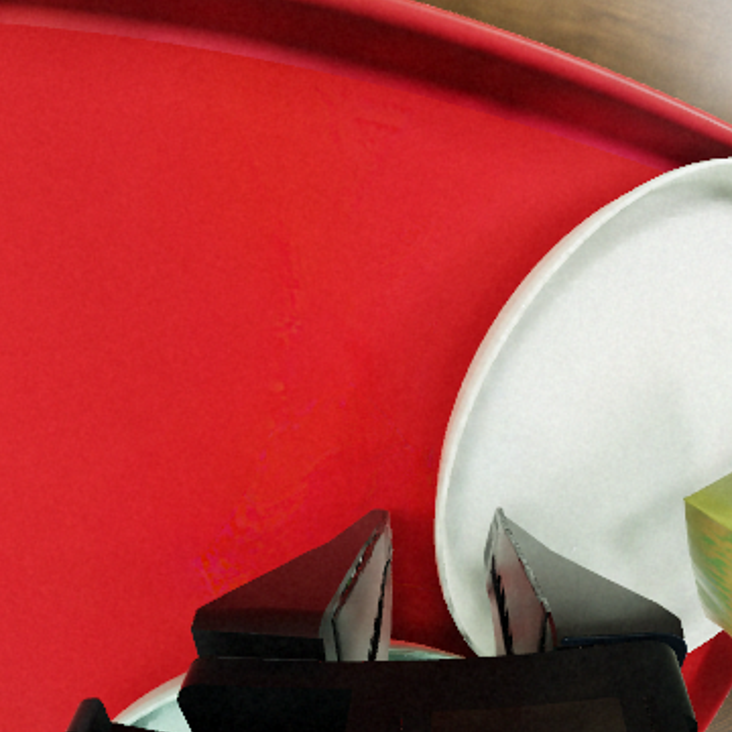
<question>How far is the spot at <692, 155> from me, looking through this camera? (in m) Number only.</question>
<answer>0.161</answer>
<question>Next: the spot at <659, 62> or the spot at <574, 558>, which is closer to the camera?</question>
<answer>spot at <659, 62></answer>
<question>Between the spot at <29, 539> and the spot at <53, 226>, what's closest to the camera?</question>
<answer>spot at <53, 226></answer>
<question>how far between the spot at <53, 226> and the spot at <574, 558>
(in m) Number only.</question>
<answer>0.180</answer>
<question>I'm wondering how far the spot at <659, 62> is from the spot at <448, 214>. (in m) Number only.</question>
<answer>0.079</answer>
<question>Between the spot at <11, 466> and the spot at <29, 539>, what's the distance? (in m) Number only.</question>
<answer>0.021</answer>
